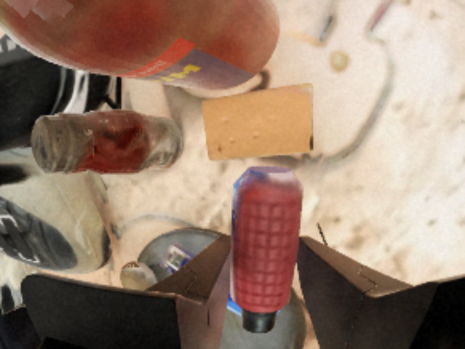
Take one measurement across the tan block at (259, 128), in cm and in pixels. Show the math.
Actual size ~ 3.4 cm
Edge pixels: (256, 91), (262, 156)
Apparent size = sqrt((262 - 256)**2 + (156 - 91)**2) = 65 px
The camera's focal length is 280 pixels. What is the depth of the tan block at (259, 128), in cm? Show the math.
Distance from the camera = focal length * actual size / apparent size = 280 * 3.4 / 65 = 14.6 cm
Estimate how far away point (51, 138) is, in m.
0.10
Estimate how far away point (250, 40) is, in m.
0.11
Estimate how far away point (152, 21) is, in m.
0.06
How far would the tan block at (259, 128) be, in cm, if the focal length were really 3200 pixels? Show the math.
Distance from the camera = focal length * actual size / apparent size = 3200 * 3.4 / 65 = 167.4 cm
